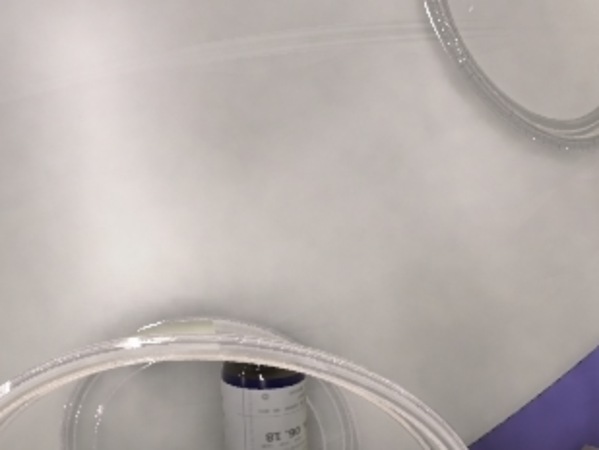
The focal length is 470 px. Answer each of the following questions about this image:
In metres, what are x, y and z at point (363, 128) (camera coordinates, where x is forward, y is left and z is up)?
(0.149, -0.021, 0.031)

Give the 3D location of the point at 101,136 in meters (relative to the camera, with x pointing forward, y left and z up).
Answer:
(0.132, 0.060, 0.027)

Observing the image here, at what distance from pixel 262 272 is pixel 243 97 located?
0.05 metres

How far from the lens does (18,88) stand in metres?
0.13

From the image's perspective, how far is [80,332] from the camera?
13.0 centimetres

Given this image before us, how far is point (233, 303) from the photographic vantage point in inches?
5.51

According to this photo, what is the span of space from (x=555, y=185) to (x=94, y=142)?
0.17 meters

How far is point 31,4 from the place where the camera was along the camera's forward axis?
12.6 centimetres

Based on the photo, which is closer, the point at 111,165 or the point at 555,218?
the point at 111,165

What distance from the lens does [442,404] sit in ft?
0.51

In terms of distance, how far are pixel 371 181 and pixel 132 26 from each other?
92 mm

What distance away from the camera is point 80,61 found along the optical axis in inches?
5.13

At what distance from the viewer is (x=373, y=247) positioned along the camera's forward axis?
14.9cm

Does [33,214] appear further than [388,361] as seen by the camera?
No

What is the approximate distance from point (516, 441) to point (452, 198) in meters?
0.10

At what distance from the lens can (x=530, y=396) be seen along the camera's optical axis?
0.16 metres

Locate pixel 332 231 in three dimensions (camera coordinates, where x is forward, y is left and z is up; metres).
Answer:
(0.146, -0.010, -0.002)

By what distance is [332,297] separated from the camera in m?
0.15

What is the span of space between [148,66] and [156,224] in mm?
49

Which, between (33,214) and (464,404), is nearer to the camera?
(33,214)
